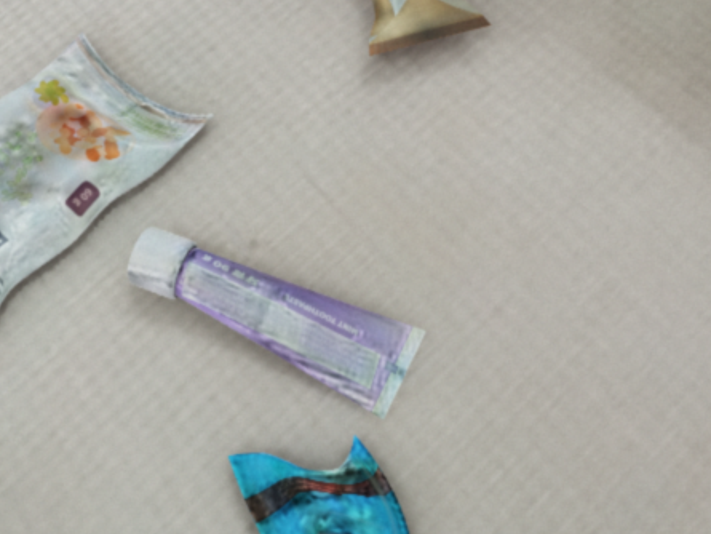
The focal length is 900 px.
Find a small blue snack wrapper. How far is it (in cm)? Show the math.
Location: (288, 510)
Opposite edges: (255, 525), (399, 503)
Size in pixels = √((399 - 255)² + (525 - 503)²) = 146 px
Actual size ≈ 7.2 cm
Distance from the camera = focal length × actual size / size in pixels = 900 × 7.2 / 146 = 44.4 cm
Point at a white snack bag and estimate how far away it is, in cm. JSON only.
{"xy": [61, 176], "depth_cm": 51.9}
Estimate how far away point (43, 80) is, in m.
0.550
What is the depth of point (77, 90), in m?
0.554
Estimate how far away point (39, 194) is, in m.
0.515
